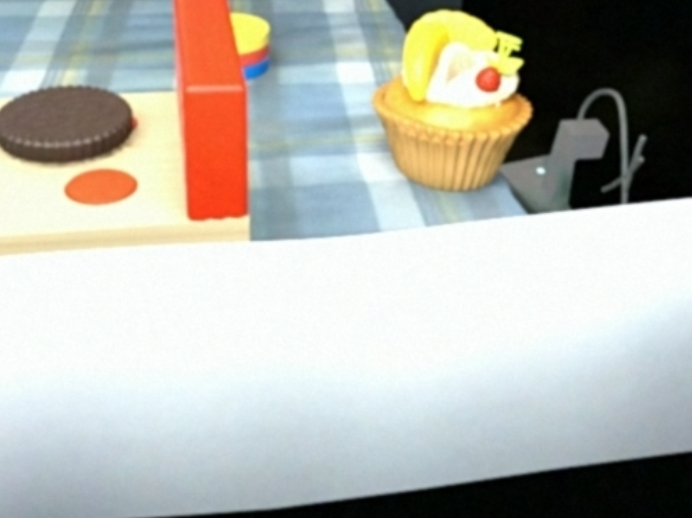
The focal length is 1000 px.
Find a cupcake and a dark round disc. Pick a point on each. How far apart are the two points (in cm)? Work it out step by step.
Cupcake: at (462, 123), depth ~ 43.5 cm
Dark round disc: at (75, 124), depth ~ 33.6 cm
Offset across the image ~ 13.7 cm
Depth offset = 43.5 - 33.6 = 9.9 cm
Distance = sqrt(offset across the image**2 + depth offset**2) = sqrt(13.7**2 + 9.9**2) = 16.9 cm
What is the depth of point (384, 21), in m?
0.65
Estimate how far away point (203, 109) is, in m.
0.29
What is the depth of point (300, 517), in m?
0.22
